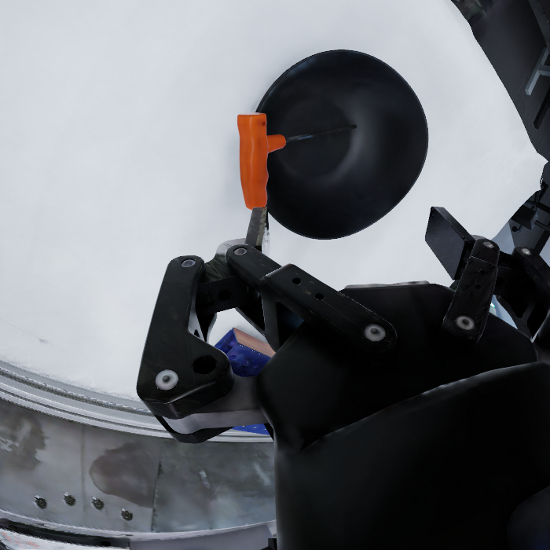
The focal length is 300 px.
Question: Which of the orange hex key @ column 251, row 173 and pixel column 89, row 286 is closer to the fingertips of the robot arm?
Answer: orange hex key @ column 251, row 173

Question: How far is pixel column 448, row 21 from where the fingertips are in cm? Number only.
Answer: 31

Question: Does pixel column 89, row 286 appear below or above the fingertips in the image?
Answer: below

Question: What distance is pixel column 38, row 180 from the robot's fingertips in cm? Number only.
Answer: 27

